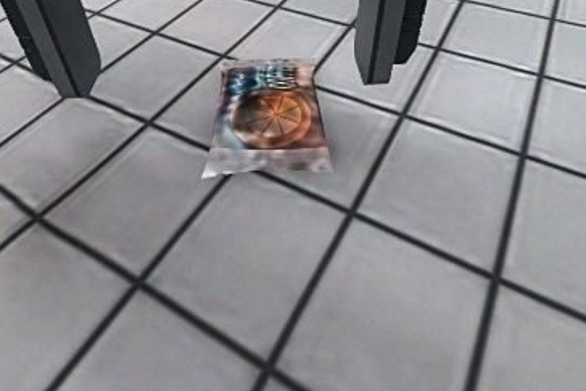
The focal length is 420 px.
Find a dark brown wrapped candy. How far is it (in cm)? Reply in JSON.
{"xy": [248, 131], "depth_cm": 13.7}
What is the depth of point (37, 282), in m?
0.109
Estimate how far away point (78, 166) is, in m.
0.137
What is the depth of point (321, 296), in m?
0.104
